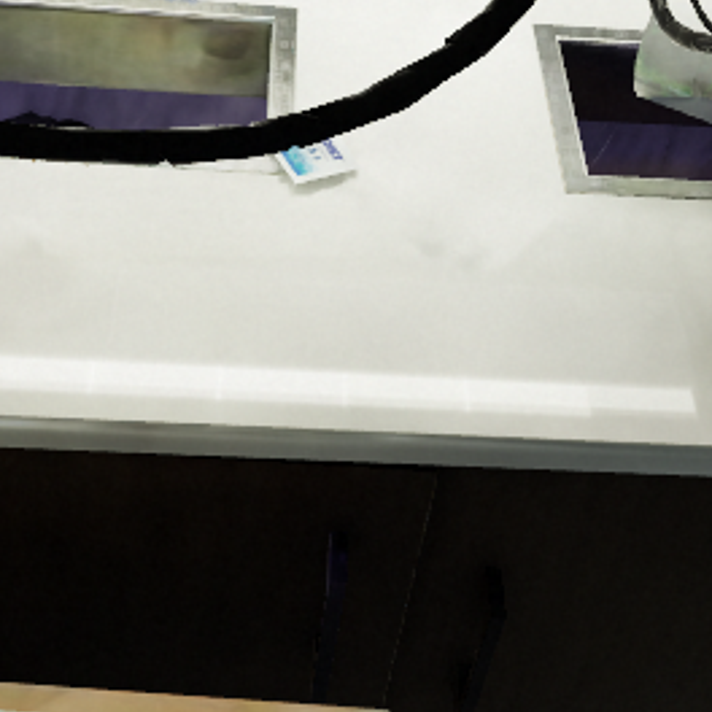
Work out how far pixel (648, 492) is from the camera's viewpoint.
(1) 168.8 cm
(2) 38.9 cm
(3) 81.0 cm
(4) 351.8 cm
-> (3) 81.0 cm
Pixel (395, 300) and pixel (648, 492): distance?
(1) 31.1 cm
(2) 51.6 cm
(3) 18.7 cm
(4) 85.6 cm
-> (3) 18.7 cm
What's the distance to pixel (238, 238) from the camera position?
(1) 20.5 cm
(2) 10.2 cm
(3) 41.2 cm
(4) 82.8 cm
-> (4) 82.8 cm
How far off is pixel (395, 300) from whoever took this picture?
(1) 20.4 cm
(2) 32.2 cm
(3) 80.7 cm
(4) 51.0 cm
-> (3) 80.7 cm
